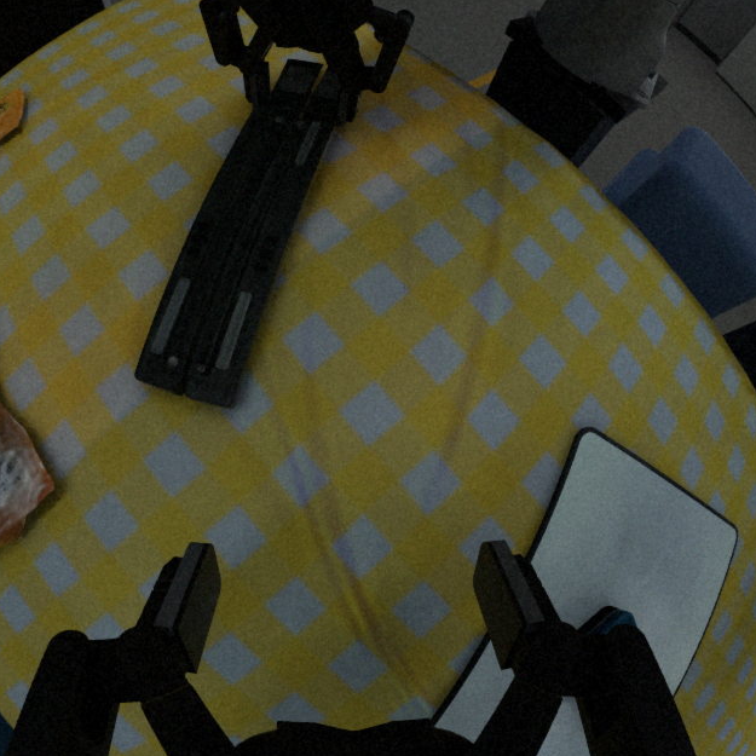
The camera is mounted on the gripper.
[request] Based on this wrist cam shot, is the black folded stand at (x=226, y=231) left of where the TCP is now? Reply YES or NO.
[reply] YES
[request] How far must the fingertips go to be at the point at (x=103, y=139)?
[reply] 13.9 inches
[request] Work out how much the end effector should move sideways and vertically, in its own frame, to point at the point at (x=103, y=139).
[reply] 7.8 inches left, 7.8 inches up
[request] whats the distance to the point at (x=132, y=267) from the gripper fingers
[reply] 8.8 inches
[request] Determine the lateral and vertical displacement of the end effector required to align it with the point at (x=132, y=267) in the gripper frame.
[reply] 5.5 inches left, 3.4 inches up
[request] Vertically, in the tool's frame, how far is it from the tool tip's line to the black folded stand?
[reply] 4.2 inches up
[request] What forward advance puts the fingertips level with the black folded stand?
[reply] 6.1 inches
